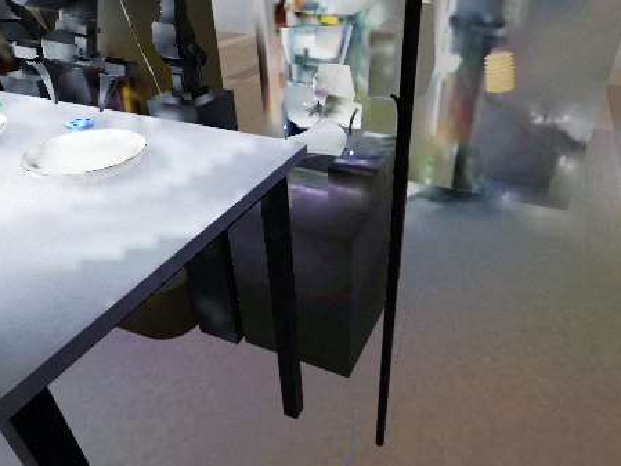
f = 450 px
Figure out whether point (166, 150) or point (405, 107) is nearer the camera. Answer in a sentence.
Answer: Point (405, 107) is closer.
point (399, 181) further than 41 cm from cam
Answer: Yes
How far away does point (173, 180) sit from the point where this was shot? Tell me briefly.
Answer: Maybe 72.1 cm.
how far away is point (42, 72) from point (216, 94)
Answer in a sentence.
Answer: I get 36.0 cm.
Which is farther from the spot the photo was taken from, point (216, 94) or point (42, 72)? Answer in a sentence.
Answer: Point (216, 94) is deeper.
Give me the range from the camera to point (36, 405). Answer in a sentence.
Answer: It's 47.7 cm away.
